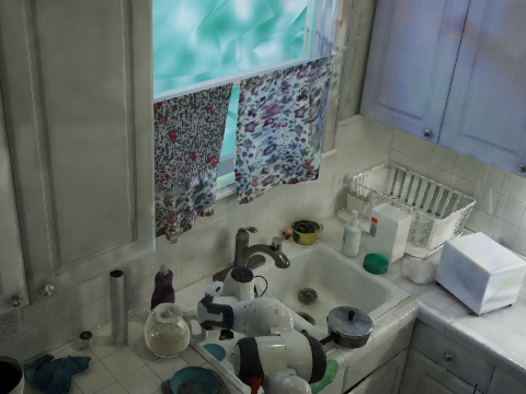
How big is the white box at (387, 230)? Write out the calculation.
Physical size ≈ 20.5 cm
Edges: (382, 254), (393, 206)
Size in pixels = √((393 - 382)² + (254 - 206)²) = 49 px
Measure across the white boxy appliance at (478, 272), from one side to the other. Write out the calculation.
Physical size ≈ 25.9 cm
Edges: (460, 300), (498, 243)
Size in pixels = √((498 - 460)² + (300 - 243)²) = 69 px
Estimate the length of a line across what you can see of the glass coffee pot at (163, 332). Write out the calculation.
Physical size ≈ 17.1 cm
Edges: (159, 304), (184, 350)
Size in pixels = √((184 - 159)² + (350 - 304)²) = 52 px
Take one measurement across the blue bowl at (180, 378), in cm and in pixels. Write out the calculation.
Physical size ≈ 14.1 cm
Edges: (171, 379), (216, 379)
Size in pixels = 216 - 171 = 45 px
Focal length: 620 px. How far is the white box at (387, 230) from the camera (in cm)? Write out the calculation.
Depth = focal length · physical size / size in pixels = 620 · 20.5 / 49 = 259.4 cm
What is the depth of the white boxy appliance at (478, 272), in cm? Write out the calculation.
Depth = focal length · physical size / size in pixels = 620 · 25.9 / 69 = 232.7 cm
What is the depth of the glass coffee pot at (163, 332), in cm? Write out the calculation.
Depth = focal length · physical size / size in pixels = 620 · 17.1 / 52 = 203.9 cm
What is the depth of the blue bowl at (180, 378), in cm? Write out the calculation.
Depth = focal length · physical size / size in pixels = 620 · 14.1 / 45 = 194.3 cm
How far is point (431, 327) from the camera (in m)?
2.312
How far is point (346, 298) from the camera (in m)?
2.575
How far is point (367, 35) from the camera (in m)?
2.526
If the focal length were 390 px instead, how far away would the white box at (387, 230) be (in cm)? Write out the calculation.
Depth = focal length · physical size / size in pixels = 390 · 20.5 / 49 = 163.2 cm
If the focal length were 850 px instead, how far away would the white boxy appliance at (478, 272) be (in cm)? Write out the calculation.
Depth = focal length · physical size / size in pixels = 850 · 25.9 / 69 = 319.1 cm
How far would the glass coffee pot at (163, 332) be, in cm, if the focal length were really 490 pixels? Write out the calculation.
Depth = focal length · physical size / size in pixels = 490 · 17.1 / 52 = 161.1 cm
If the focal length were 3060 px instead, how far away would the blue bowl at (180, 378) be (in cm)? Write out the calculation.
Depth = focal length · physical size / size in pixels = 3060 · 14.1 / 45 = 958.8 cm
